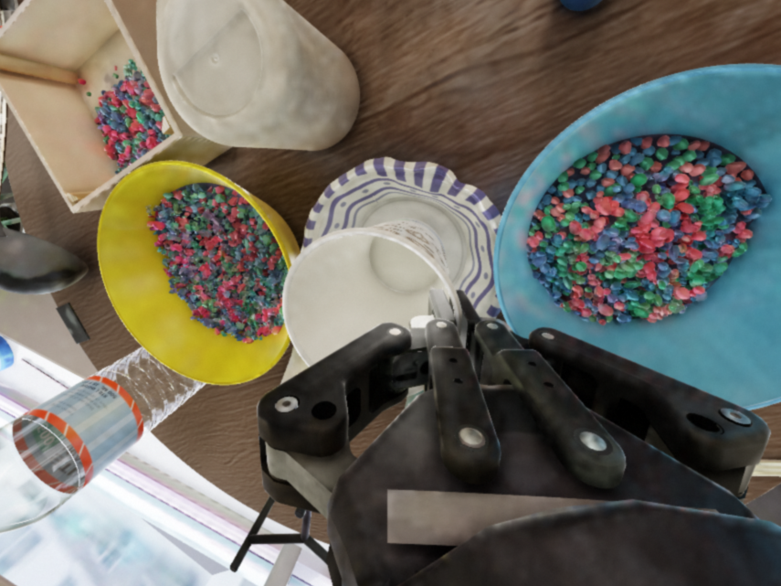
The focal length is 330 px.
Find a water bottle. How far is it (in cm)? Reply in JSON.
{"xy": [142, 393], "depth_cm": 25.1}
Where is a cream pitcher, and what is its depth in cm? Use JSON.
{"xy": [233, 27], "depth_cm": 15.0}
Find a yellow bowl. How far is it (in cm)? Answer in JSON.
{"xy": [197, 319], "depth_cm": 30.0}
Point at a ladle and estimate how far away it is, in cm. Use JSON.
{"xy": [12, 261], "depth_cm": 29.7}
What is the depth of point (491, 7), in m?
0.207
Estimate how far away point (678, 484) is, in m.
0.066
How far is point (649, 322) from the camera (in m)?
0.220
